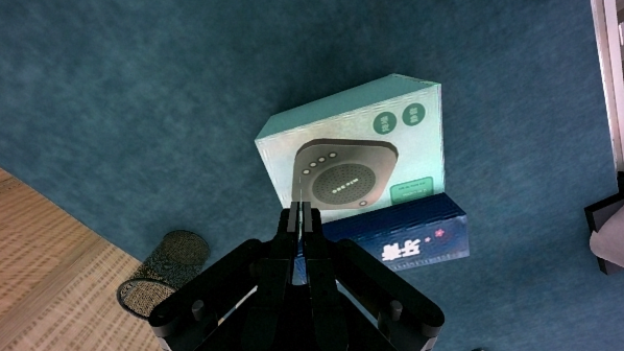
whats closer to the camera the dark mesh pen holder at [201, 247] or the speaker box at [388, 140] The speaker box
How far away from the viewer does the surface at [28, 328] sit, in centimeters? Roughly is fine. Roughly 56 cm
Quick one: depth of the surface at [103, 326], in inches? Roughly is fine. Roughly 28 in
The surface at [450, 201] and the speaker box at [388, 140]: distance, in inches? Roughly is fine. Roughly 3 in
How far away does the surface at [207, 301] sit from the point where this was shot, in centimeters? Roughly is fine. Roughly 10 cm
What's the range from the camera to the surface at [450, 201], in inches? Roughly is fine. Roughly 8 in
